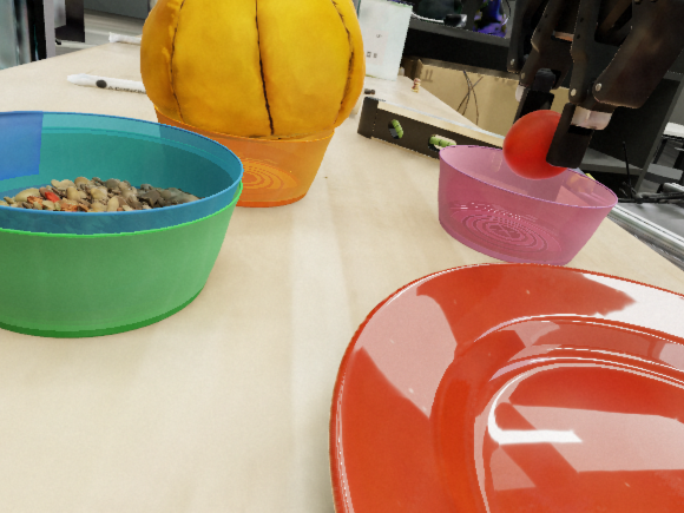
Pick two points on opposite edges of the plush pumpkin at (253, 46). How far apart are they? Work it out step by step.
Physical size ≈ 12.5 cm
Opposite edges: (142, 30), (365, 62)
Size in pixels = √((365 − 142)² + (62 − 30)²) = 225 px
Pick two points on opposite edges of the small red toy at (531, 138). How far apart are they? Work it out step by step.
Physical size ≈ 4.3 cm
Opposite edges: (529, 113), (536, 180)
Size in pixels = √((536 − 529)² + (180 − 113)²) = 67 px
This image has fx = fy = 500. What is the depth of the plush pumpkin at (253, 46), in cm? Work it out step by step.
Distance from the camera = focal length × physical size / size in pixels = 500 × 12.5 / 225 = 27.8 cm
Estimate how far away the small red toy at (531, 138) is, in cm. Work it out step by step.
Distance from the camera = focal length × physical size / size in pixels = 500 × 4.3 / 67 = 32.1 cm
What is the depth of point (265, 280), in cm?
24.1
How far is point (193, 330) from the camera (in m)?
0.197
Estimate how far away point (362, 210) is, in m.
0.350
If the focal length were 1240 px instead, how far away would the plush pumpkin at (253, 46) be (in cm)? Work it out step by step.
Distance from the camera = focal length × physical size / size in pixels = 1240 × 12.5 / 225 = 68.9 cm
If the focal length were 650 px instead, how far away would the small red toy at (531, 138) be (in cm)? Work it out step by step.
Distance from the camera = focal length × physical size / size in pixels = 650 × 4.3 / 67 = 41.7 cm
